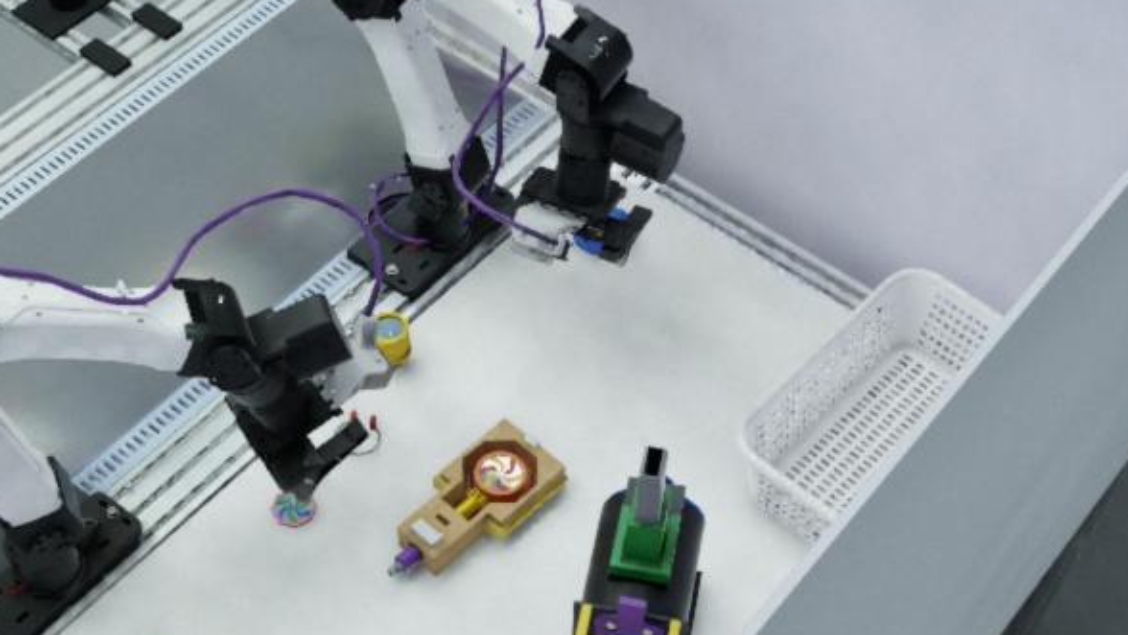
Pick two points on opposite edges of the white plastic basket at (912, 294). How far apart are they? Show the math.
Physical span ≈ 34.1 cm
Opposite edges: (757, 504), (945, 279)
Apparent span = √((945 - 757)² + (504 - 279)²) = 293 px
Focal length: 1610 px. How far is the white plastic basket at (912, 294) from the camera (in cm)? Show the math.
Depth = focal length · physical span / apparent span = 1610 · 34.1 / 293 = 187.4 cm
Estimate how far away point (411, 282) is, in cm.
187.8
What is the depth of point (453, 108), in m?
1.76
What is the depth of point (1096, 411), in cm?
126.4
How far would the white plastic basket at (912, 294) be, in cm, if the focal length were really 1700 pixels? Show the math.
Depth = focal length · physical span / apparent span = 1700 · 34.1 / 293 = 197.8 cm
